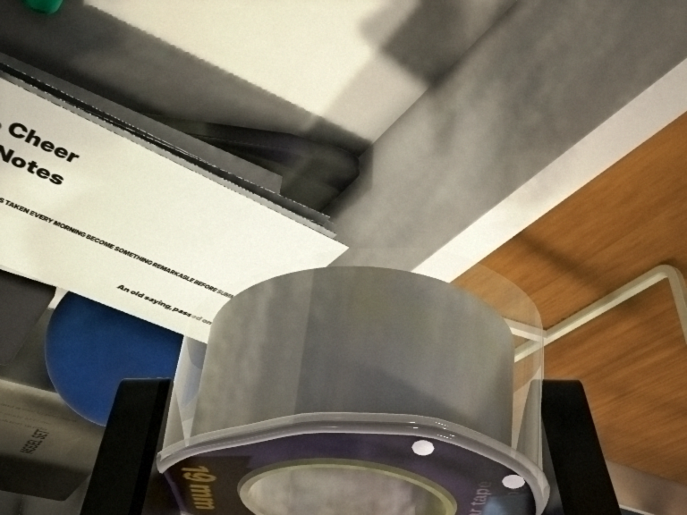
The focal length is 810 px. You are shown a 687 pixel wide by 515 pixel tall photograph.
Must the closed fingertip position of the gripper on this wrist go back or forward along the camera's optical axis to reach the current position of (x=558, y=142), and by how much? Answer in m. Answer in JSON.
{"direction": "forward", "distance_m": 0.067}

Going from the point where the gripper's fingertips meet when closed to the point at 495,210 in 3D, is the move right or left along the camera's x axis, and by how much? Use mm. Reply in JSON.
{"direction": "right", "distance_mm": 37}

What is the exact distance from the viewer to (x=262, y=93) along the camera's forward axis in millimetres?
246

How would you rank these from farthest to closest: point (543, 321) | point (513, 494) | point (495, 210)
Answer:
point (543, 321)
point (495, 210)
point (513, 494)

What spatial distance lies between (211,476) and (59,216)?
0.496 ft

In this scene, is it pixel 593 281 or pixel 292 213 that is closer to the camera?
pixel 292 213

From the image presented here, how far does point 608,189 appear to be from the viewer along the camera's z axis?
105.1 centimetres

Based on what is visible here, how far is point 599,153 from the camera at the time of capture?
0.18 metres

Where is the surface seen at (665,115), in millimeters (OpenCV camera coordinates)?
(69, -31, 175)

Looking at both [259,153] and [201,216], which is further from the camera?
[259,153]

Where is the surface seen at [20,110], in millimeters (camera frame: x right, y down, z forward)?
(-81, -37, 202)

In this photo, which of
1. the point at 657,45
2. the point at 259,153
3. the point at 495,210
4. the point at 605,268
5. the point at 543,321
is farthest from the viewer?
the point at 543,321

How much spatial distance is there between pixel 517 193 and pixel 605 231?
98.3 cm

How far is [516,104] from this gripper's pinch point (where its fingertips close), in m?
0.11

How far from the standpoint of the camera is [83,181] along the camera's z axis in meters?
0.22

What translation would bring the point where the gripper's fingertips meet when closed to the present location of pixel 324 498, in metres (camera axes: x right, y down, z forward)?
(-0.004, 0.014, 0.001)

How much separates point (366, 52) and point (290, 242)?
5.9 cm

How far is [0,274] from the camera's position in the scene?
273 millimetres

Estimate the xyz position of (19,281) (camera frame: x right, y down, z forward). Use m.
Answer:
(-0.110, 0.008, 0.276)

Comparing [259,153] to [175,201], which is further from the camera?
[259,153]

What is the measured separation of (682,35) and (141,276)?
0.555 ft

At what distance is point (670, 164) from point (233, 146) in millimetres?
886

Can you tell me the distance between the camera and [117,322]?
0.918 feet

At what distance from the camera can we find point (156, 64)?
0.776 ft

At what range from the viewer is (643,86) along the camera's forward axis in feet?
0.56

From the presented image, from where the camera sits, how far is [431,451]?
0.09 meters

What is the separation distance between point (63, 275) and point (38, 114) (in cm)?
7.0
